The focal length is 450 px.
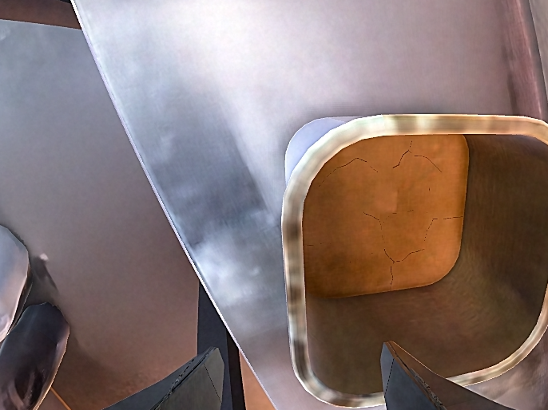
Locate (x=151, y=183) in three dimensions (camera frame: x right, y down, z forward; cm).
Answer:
(-7.0, -1.3, 25.4)

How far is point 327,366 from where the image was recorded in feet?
0.669

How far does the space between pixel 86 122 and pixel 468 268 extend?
93.3 centimetres

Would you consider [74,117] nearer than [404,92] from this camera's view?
No

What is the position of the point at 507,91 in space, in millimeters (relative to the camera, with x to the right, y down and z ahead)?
(147, -77, 259)

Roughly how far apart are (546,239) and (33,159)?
1069 millimetres

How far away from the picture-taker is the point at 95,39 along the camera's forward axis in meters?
0.224

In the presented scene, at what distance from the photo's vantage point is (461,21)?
242 millimetres

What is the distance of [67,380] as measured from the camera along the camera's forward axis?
1183 millimetres

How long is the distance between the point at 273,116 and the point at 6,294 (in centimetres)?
88.1

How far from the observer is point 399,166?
24.3 centimetres

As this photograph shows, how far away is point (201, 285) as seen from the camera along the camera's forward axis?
2.872 ft

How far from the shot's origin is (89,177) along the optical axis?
1.014m

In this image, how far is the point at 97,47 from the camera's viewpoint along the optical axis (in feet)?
0.740

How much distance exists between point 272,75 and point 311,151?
0.347 feet

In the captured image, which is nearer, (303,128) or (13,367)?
(303,128)

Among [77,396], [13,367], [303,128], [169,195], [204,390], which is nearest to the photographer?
[204,390]

